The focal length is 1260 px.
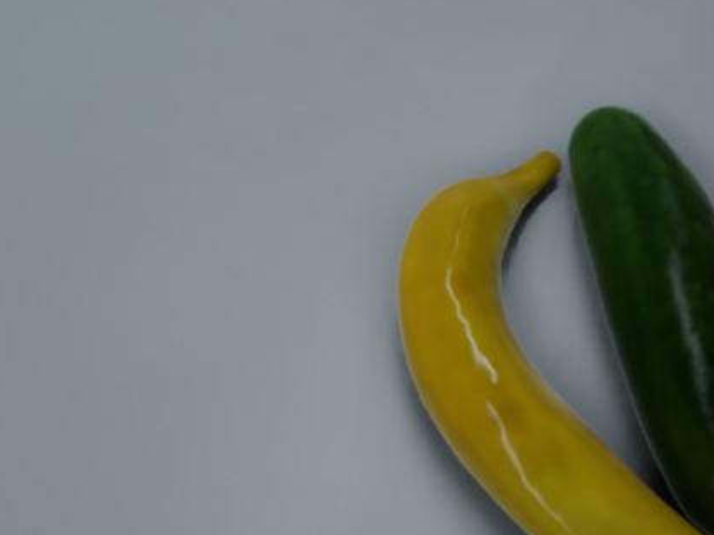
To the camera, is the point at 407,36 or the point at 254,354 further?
the point at 407,36

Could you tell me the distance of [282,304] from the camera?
460 millimetres

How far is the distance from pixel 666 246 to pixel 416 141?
0.117 meters

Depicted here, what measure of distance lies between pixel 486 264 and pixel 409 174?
0.069 metres

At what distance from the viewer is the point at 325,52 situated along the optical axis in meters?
0.524

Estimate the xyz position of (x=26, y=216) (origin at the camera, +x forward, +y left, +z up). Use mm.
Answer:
(487, 130, 20)

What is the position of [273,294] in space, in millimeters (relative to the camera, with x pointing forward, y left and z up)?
(463, 31, -10)

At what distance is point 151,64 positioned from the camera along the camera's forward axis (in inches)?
20.72

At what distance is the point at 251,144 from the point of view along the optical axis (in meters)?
0.500

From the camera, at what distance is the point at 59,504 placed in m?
0.422

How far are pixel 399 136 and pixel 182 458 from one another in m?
0.156

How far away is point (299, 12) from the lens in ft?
1.762

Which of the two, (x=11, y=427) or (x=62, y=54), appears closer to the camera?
(x=11, y=427)

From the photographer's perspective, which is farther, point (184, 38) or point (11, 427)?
point (184, 38)

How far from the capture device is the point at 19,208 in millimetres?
490

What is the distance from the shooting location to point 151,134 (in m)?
0.506

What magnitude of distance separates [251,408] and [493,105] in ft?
0.522
